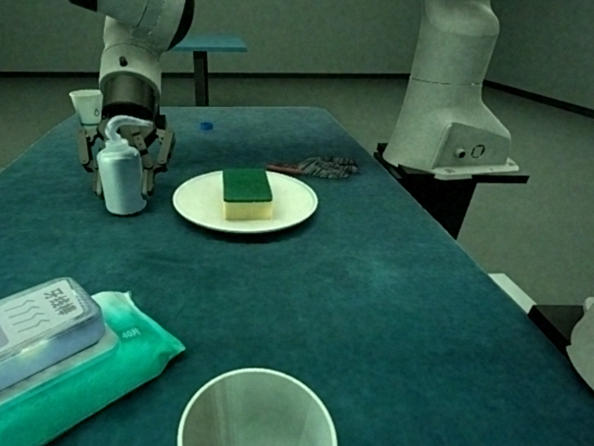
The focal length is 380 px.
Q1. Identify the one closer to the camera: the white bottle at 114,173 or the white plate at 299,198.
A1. the white bottle

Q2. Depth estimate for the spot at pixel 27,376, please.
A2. 8.3 in

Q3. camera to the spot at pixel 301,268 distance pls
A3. 16.9 in

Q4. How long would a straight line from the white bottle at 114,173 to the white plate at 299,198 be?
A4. 10.1 in

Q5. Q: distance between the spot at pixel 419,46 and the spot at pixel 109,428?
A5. 26.8 in

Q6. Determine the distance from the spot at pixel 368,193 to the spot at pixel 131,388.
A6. 18.2 in

